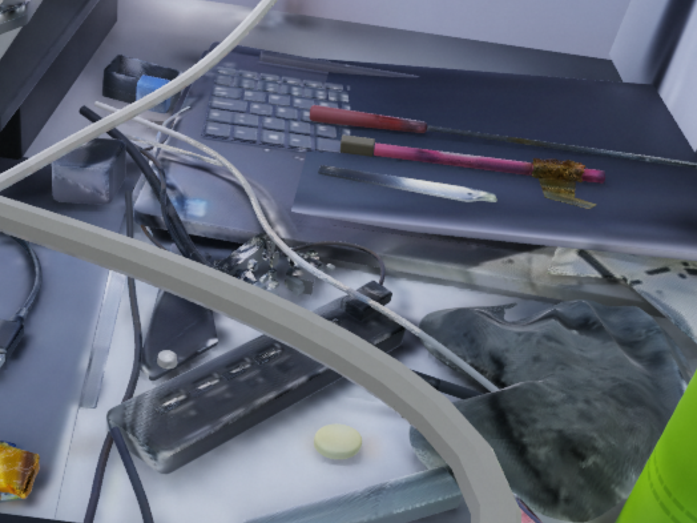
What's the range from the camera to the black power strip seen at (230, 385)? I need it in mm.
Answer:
449 millimeters
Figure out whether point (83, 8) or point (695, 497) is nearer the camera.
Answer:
Point (695, 497)
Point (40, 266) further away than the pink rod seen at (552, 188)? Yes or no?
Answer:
No
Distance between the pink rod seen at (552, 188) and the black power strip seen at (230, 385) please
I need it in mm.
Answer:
288 millimeters
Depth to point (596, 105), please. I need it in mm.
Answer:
751 millimeters
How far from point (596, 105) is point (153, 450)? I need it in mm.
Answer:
485 millimeters
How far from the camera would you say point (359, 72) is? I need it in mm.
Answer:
758 millimeters
